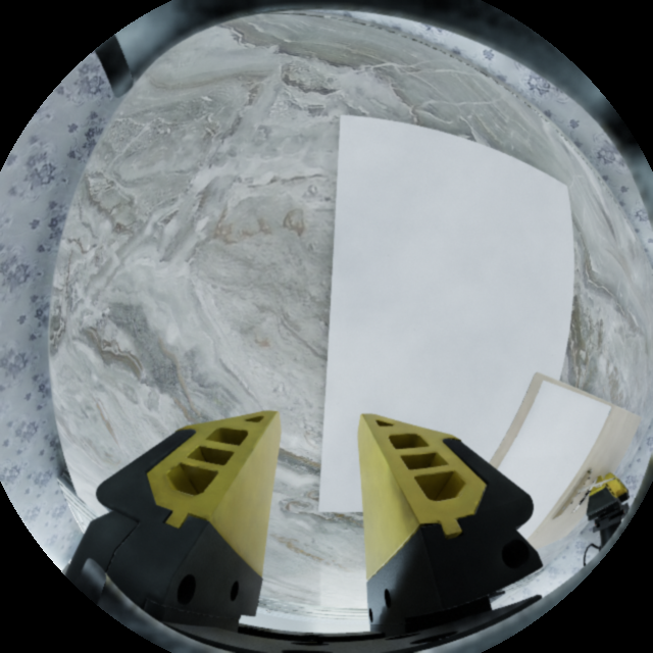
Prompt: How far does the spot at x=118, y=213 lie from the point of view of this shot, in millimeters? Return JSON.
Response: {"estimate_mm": 132}

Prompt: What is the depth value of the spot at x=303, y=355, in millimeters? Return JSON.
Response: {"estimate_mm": 148}

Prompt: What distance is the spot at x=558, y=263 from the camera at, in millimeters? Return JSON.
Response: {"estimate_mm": 135}

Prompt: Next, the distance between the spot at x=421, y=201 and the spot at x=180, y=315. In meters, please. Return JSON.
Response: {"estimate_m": 0.17}

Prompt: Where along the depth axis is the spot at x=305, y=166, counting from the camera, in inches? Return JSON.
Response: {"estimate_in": 5}

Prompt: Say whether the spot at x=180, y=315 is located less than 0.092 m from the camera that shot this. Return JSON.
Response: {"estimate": false}

